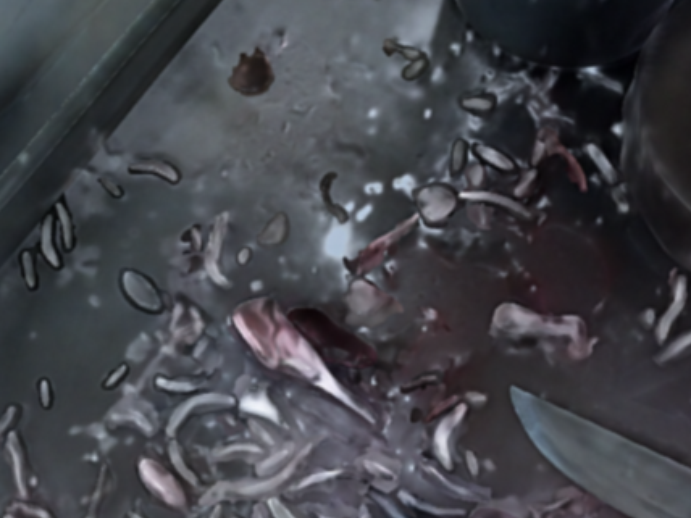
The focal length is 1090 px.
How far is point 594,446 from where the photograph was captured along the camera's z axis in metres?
0.73

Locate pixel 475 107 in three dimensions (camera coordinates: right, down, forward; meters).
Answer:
(0.108, -0.126, 0.921)

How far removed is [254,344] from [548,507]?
23.3 cm

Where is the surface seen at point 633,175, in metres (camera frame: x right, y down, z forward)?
(0.224, -0.065, 0.858)

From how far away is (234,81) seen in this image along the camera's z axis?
0.94m

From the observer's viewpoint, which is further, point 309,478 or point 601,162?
point 601,162

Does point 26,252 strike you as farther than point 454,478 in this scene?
Yes

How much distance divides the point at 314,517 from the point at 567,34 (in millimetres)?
454

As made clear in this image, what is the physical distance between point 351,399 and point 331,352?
0.126ft

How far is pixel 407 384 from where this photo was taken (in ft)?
2.51

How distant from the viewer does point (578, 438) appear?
0.74 meters

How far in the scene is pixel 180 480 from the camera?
0.72 m

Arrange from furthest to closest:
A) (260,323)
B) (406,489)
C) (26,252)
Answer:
1. (26,252)
2. (260,323)
3. (406,489)

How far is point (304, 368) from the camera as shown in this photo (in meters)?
0.76

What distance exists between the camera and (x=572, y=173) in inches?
34.66

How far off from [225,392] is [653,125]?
0.38 m

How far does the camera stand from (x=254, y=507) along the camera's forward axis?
2.337ft
